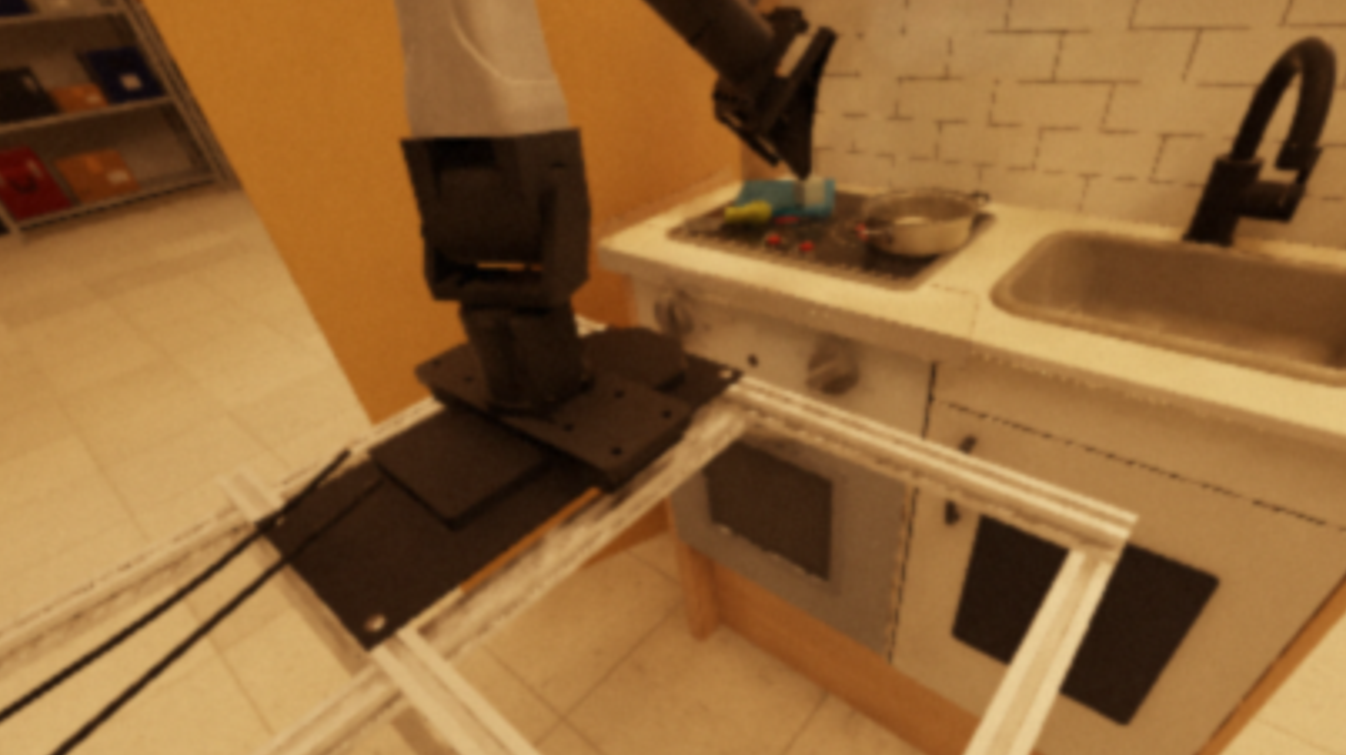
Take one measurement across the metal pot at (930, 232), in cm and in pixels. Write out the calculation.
True size ≈ 10.5 cm
Edges: (845, 220), (971, 220)
Size in pixels = 971 − 845 = 126 px
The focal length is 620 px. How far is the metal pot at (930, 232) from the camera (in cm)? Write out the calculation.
Depth = focal length × true size ÷ size in pixels = 620 × 10.5 ÷ 126 = 51.7 cm
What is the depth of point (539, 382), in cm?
35.6
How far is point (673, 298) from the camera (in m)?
0.617
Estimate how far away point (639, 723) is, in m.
0.958
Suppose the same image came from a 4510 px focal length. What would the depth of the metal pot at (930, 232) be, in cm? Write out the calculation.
Depth = focal length × true size ÷ size in pixels = 4510 × 10.5 ÷ 126 = 375.8 cm
